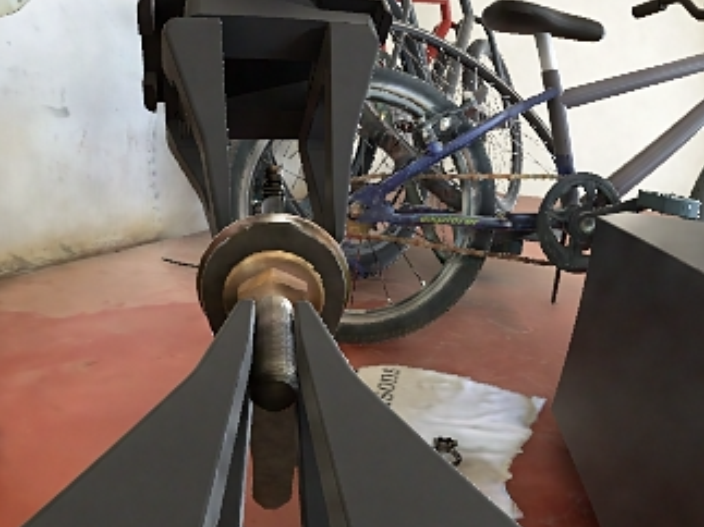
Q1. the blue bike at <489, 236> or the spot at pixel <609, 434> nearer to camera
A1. spot at pixel <609, 434>

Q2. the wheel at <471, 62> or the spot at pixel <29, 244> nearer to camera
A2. spot at pixel <29, 244>

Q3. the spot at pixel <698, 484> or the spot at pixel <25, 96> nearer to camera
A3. spot at pixel <698, 484>

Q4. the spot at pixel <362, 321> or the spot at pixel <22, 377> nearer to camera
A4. spot at pixel <22, 377>

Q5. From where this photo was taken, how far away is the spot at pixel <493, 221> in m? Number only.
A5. 0.632

